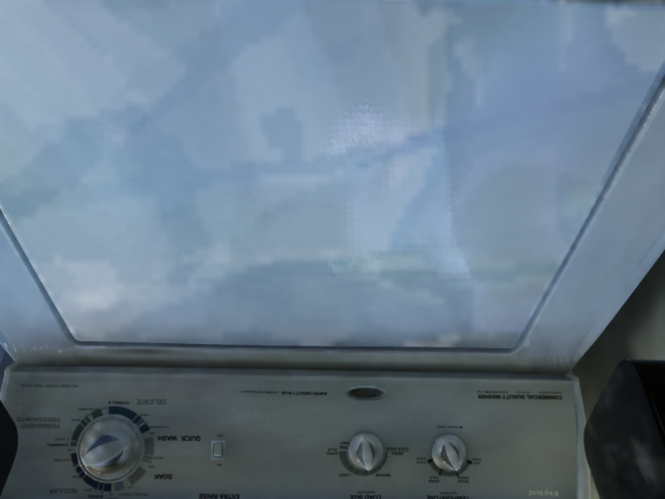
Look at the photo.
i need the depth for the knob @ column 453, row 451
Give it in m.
It's 0.679 meters away.
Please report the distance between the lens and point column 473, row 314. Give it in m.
I'd estimate 0.648 meters.
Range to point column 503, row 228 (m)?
It's 0.535 meters away.
